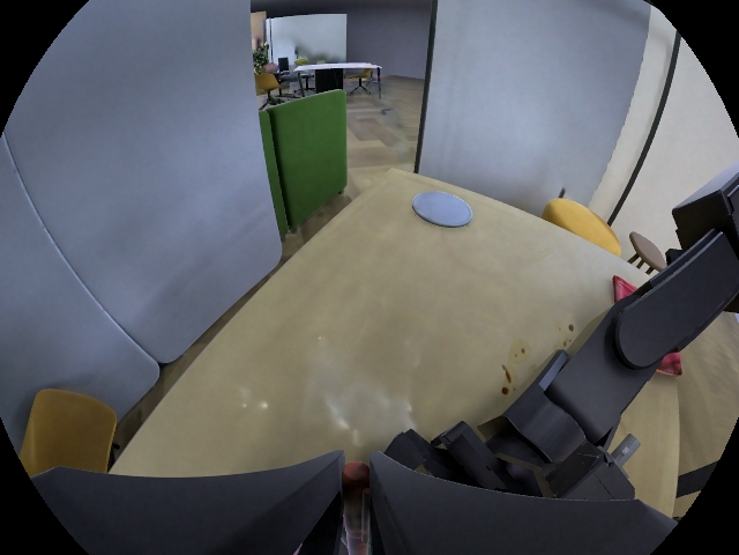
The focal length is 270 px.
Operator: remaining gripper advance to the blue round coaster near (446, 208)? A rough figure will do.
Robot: Looks like 32 cm.
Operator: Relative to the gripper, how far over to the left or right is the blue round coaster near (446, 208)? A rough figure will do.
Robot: Something like 13 cm right.
